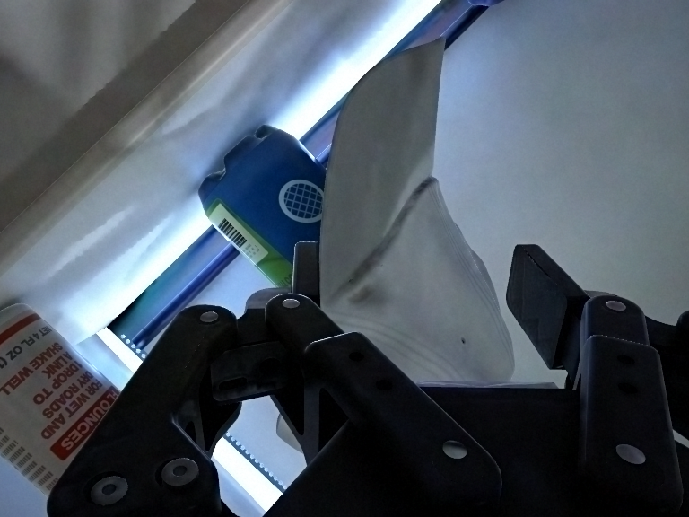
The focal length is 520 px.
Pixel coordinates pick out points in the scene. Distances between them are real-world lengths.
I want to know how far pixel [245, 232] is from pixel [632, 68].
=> approximately 613 mm
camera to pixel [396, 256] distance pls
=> approximately 256 mm
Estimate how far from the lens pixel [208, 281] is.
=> approximately 572 mm
